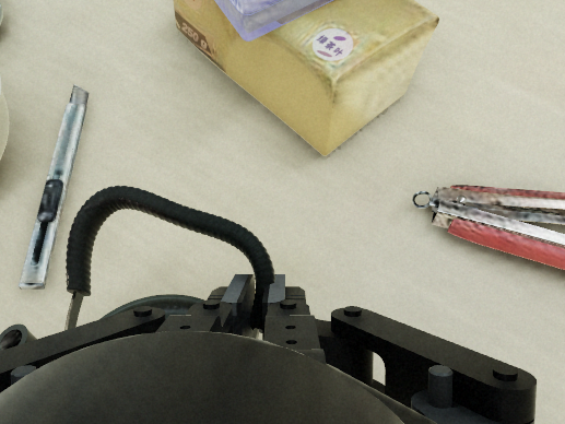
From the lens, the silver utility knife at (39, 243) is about 0.301 m away.
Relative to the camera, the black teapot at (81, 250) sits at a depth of 0.197 m.
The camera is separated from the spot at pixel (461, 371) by 0.115 m.
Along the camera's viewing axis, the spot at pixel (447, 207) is 0.314 m out.
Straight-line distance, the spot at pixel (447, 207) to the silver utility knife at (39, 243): 0.229 m.
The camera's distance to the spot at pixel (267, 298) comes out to 0.169 m.
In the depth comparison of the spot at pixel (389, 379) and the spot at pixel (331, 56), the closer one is the spot at pixel (389, 379).
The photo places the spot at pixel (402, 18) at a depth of 0.325 m.
